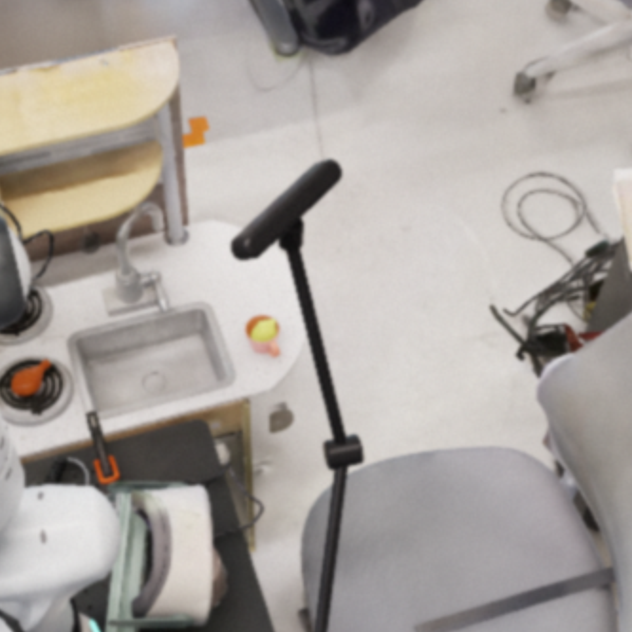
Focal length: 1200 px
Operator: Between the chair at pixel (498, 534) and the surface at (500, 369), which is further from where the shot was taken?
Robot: surface at (500, 369)
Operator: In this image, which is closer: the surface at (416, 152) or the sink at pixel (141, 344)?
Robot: sink at pixel (141, 344)
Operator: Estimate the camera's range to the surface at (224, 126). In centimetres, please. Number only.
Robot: 313
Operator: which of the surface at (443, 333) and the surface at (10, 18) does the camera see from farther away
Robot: surface at (10, 18)
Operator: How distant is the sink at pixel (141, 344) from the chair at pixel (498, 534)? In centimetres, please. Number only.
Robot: 69
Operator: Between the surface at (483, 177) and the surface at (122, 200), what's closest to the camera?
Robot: surface at (122, 200)
